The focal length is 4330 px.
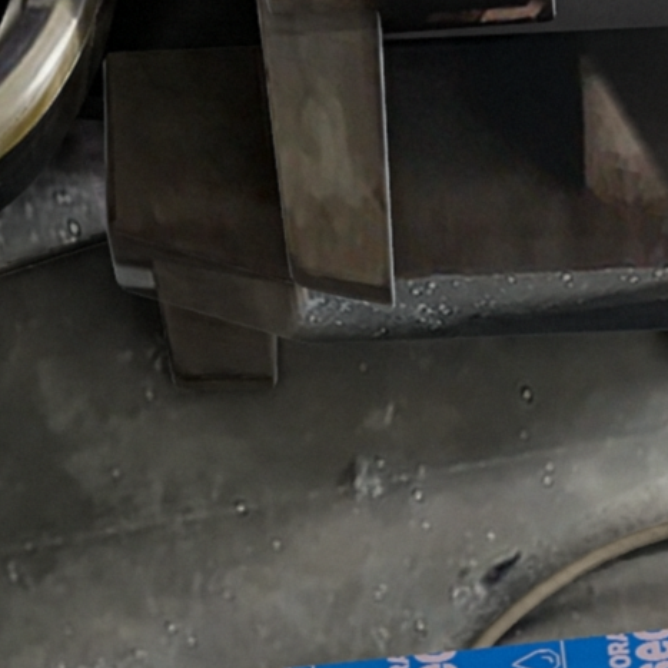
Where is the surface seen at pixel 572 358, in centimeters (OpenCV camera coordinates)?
(13.2, 1.3, 238.6)

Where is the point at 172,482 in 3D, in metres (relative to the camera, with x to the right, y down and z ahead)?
(-0.088, 0.081, 2.357)

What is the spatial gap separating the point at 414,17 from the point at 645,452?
0.940 feet

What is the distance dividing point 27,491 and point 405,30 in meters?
0.34

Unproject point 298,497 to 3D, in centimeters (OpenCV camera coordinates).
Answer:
(-1.9, 8.8, 234.2)

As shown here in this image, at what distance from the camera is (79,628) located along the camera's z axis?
2299 mm

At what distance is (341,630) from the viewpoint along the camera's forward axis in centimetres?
228.1

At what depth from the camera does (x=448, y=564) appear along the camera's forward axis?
2.30 meters

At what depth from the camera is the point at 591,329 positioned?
2.35 meters

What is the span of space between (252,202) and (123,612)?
24.0 centimetres

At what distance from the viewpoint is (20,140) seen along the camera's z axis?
2437 mm

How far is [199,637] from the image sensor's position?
228.7cm

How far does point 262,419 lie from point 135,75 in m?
0.21

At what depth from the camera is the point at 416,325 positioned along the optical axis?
2.35 metres

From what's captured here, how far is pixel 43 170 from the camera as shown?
249.9 cm

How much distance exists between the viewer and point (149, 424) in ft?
7.83
